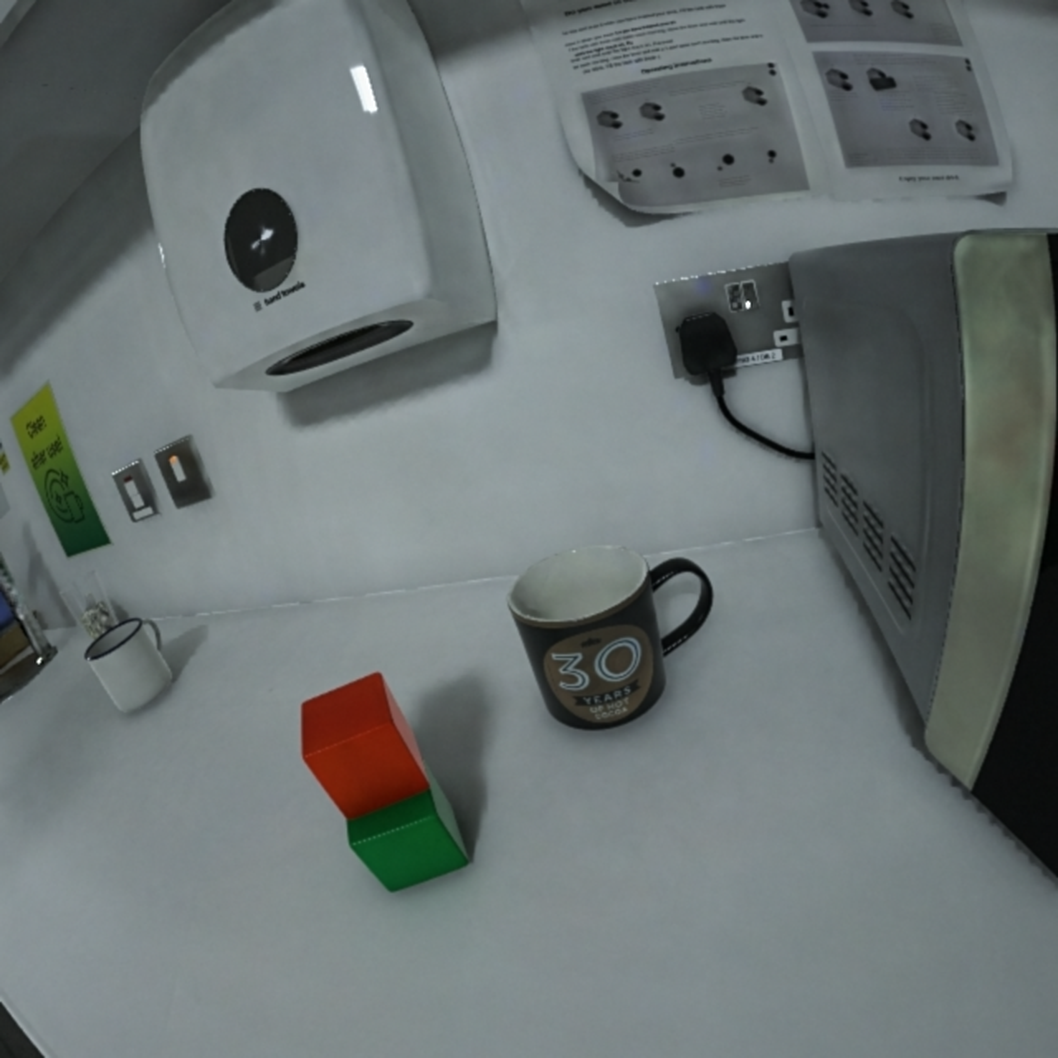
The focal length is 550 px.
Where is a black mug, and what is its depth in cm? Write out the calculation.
Position in the image: (587, 589)
Endpoints: (529, 662), (713, 593)
Span in the image = sqrt((713 - 529)^2 + (662 - 593)^2) = 197 px
Actual span ≈ 12.8 cm
Depth = focal length * actual span / span in the image = 550 * 12.8 / 197 = 35.7 cm
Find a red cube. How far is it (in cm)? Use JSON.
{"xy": [349, 766], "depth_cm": 23.6}
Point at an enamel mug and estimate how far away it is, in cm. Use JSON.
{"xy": [118, 660], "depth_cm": 47.7}
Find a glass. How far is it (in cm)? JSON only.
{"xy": [75, 595], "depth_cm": 67.1}
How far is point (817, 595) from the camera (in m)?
0.388
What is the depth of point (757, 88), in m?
0.320
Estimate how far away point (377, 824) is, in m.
0.241
